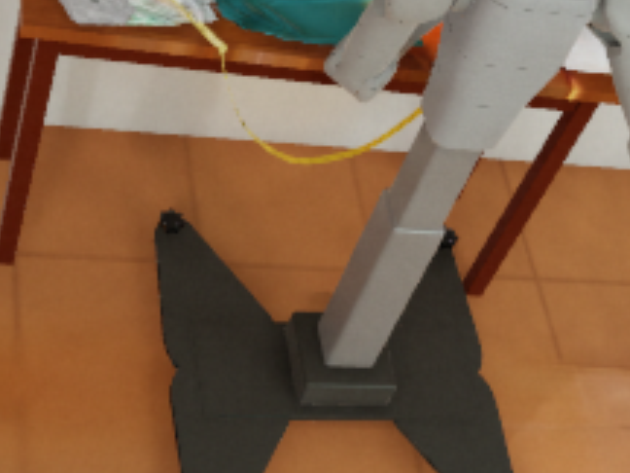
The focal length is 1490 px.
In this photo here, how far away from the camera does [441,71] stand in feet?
8.881

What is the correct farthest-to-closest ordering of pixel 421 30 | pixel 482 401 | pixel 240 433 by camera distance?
pixel 482 401 > pixel 240 433 > pixel 421 30

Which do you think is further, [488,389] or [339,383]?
[488,389]

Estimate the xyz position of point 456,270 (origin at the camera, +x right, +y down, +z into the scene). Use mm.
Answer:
(357, 85, 3749)

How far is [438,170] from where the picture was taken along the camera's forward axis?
2862 mm

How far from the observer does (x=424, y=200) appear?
9.603 ft

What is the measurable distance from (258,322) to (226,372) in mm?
169

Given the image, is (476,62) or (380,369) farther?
(380,369)

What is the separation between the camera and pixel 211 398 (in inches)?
129.76

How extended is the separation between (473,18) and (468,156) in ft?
1.217

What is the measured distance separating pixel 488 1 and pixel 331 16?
643mm

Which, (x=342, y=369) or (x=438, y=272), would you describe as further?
(x=438, y=272)

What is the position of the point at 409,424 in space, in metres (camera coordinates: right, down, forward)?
(0.217, 0.431, 3.406)

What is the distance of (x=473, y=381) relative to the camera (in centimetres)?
354.0

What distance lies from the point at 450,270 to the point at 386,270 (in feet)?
2.277

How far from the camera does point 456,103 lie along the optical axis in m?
2.690

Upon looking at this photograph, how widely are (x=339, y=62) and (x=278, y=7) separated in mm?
360

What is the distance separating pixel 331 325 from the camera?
3.307m

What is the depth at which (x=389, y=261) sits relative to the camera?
3055 mm

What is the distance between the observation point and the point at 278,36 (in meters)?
2.992

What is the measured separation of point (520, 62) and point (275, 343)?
3.613ft

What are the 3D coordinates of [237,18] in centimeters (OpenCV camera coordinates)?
(-15.5, -43.7, 298.8)

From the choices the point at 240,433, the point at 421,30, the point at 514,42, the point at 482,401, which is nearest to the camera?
the point at 514,42
